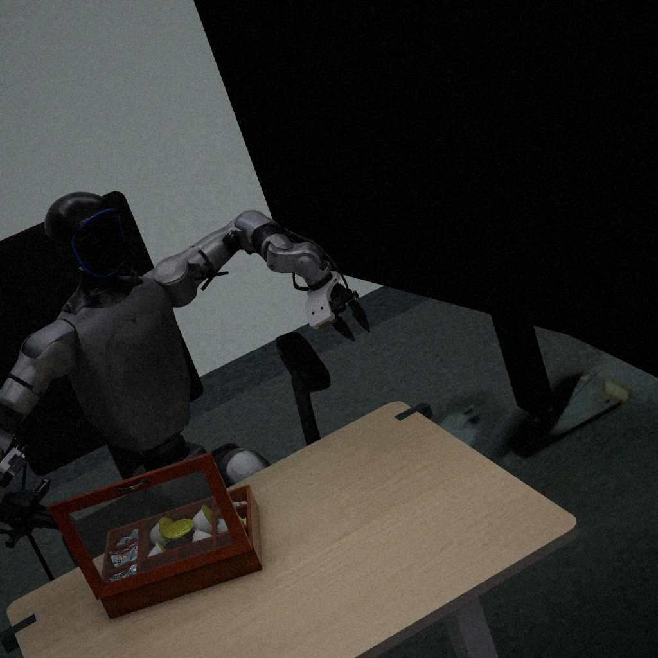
1. Give me the range from the camera to the brown wooden compartment box at (x=200, y=531). Reply in plain English.
1.89 m.
2. In terms of distance from the camera, by what margin does the point at (x=99, y=292) exceed the point at (x=365, y=639)? Reply in plain English.
The point at (x=99, y=292) sits 0.47 m further back.
3. Estimate depth: the point at (x=258, y=493). Reply in plain English.
The depth is 2.16 m.
4. Give an estimate of the distance between the brown wooden compartment box at (x=200, y=531) and the point at (x=4, y=402). Reply in plain English.
Looks like 0.45 m.
5. Depth to the point at (x=4, y=402), please. Reply in plain English.
I'd estimate 2.08 m.
6. How far back from the lens is the point at (x=57, y=358)? Reply in plain English.
Maybe 2.10 m.
7. Under 1 m from the camera, the point at (x=184, y=380)?
No
